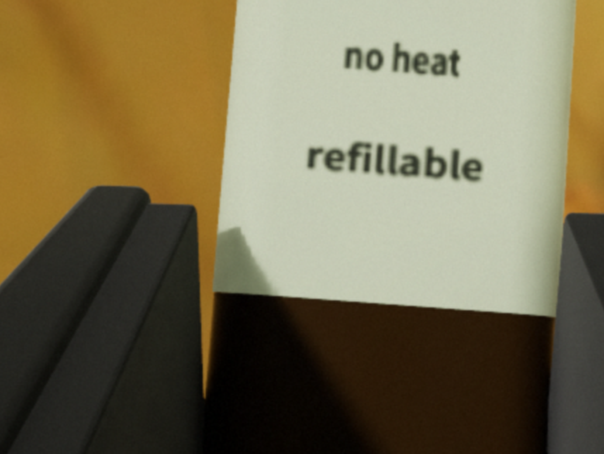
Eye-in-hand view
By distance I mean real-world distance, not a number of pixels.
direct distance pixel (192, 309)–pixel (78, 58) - 114 mm
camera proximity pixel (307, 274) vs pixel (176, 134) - Pixel (307, 274)
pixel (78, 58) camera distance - 179 mm
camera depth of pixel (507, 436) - 75 mm
